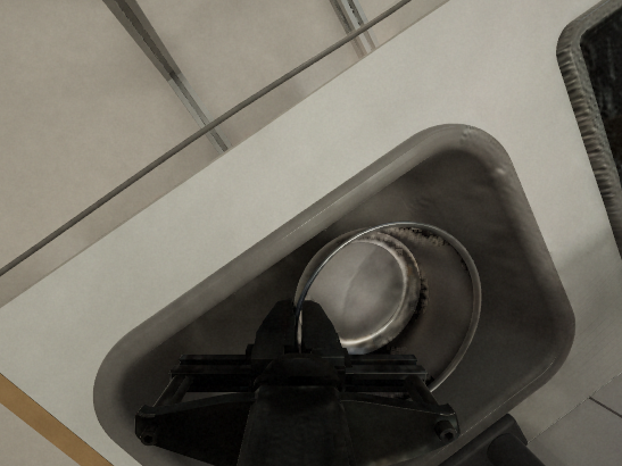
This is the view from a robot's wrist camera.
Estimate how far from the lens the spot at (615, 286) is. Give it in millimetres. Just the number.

160

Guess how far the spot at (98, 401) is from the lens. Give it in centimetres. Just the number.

9.4

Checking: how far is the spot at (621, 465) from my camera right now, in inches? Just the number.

5.5

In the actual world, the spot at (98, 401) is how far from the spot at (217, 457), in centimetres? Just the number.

7.4

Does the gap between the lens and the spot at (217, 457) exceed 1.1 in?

Yes.

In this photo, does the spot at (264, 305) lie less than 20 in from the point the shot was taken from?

Yes.

